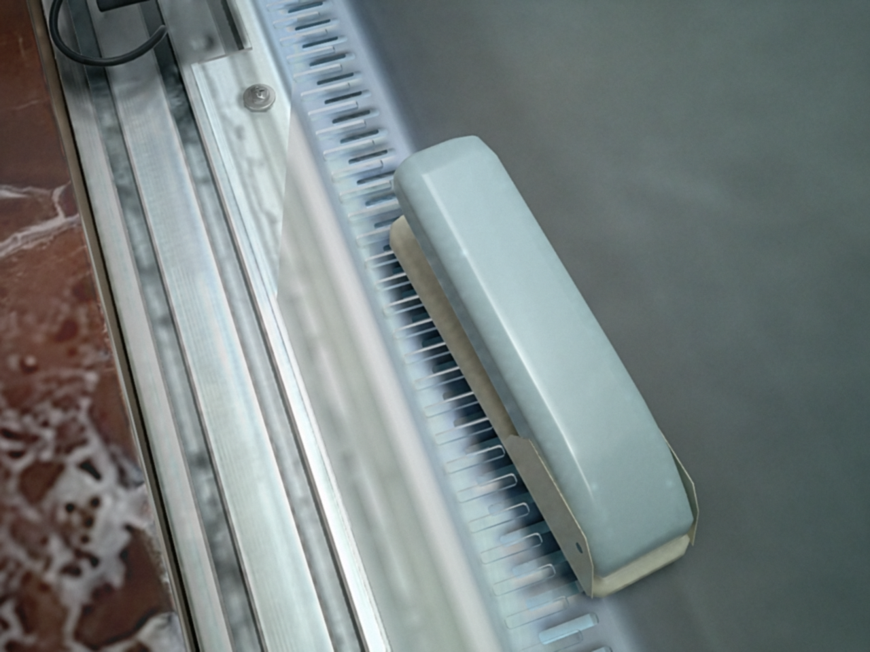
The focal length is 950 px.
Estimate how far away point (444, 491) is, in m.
0.324
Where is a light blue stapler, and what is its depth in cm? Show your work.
Position in the image: (582, 387)
Endpoints: (420, 150), (657, 569)
Size in pixels = sqrt((657 - 420)^2 + (569 - 150)^2) = 481 px
Real size: about 15.6 cm
Distance = focal length * real size / size in pixels = 950 * 15.6 / 481 = 30.8 cm
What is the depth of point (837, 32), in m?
0.428
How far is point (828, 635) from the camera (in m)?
0.305
